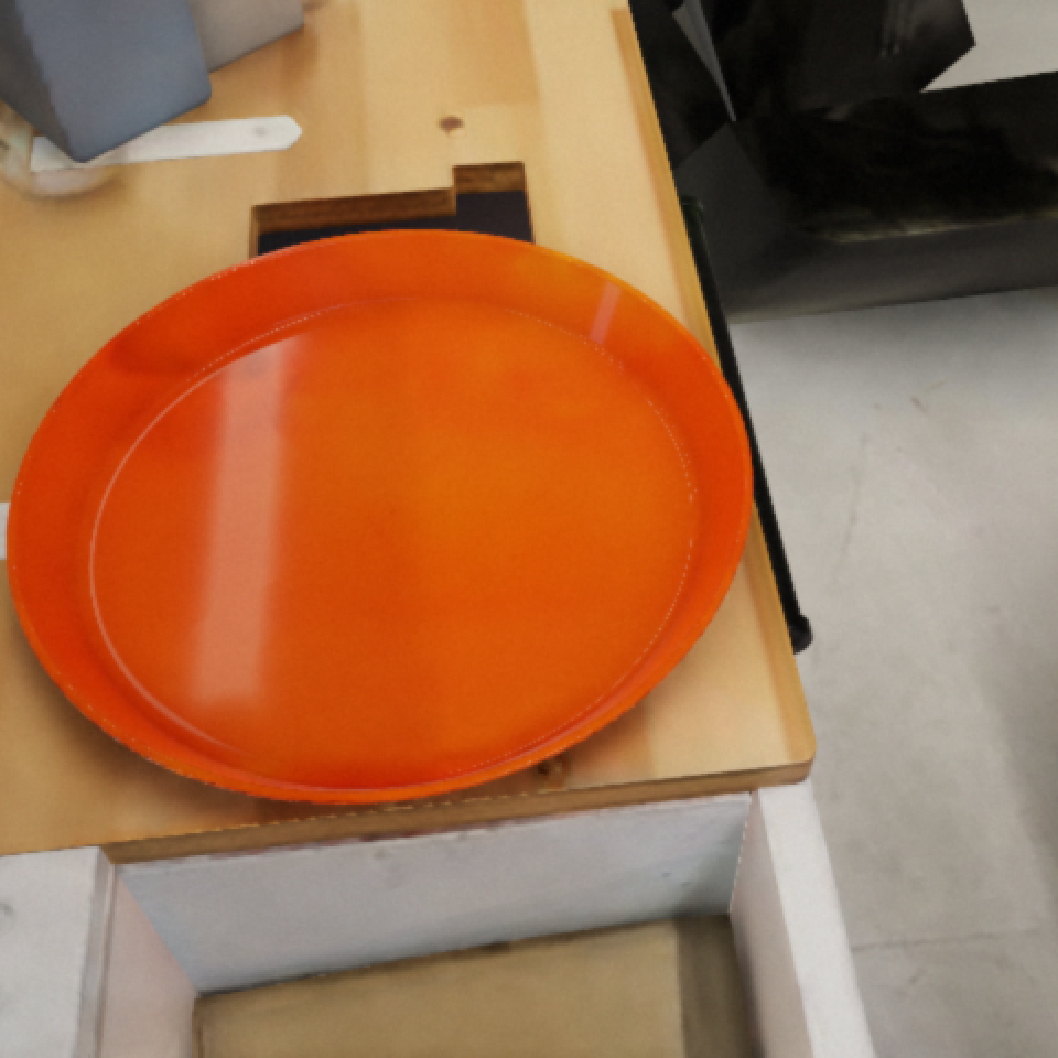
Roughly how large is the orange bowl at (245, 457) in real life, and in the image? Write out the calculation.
True span ≈ 18.5 cm
Edge pixels: (8, 578), (751, 455)
Span in the image = √((751 - 8)² + (578 - 455)²) = 753 px
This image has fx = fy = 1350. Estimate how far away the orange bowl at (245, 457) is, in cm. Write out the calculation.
Depth = focal length × true span / span in the image = 1350 × 18.5 / 753 = 33.2 cm
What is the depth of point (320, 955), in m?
0.36
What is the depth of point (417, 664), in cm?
32.4
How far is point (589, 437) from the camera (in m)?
0.37
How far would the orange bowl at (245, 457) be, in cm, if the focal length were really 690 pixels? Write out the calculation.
Depth = focal length × true span / span in the image = 690 × 18.5 / 753 = 17.0 cm
